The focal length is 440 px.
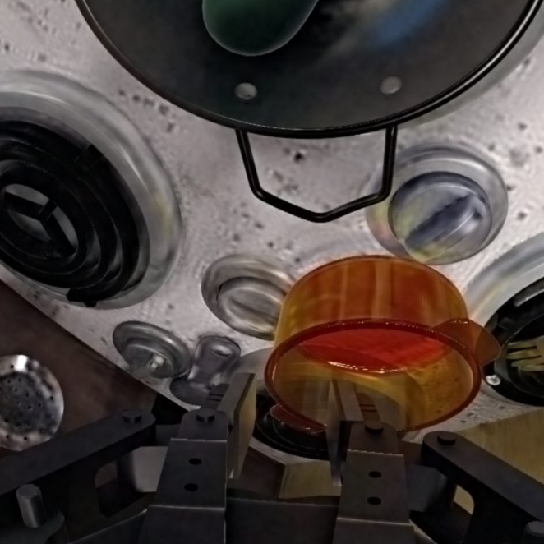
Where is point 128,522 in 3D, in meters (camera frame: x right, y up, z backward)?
(-0.026, -0.044, -0.066)

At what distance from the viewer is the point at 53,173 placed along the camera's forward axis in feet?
0.510

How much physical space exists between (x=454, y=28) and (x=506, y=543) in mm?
107

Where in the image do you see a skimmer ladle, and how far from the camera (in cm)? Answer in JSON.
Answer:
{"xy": [5, 404], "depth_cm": 18.0}

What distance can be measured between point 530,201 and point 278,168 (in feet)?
0.314

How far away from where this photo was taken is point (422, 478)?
95mm

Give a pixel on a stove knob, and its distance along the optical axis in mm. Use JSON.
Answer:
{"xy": [436, 216], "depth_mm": 143}

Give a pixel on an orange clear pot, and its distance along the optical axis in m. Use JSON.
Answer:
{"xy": [426, 377], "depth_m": 0.195}

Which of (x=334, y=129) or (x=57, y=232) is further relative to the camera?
(x=57, y=232)

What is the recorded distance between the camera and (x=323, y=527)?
6.7cm

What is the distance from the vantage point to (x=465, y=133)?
13.1cm

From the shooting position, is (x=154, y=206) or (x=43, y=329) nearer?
(x=154, y=206)

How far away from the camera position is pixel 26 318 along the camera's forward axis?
25.7 cm

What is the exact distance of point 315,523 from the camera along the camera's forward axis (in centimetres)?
6.9

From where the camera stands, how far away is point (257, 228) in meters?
0.180

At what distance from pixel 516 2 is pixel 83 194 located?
15.8 cm

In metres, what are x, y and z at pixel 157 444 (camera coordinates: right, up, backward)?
(-0.029, -0.043, -0.102)

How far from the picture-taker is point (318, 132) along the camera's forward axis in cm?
8.9

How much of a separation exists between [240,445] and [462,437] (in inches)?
2.44

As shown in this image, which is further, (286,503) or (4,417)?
(4,417)
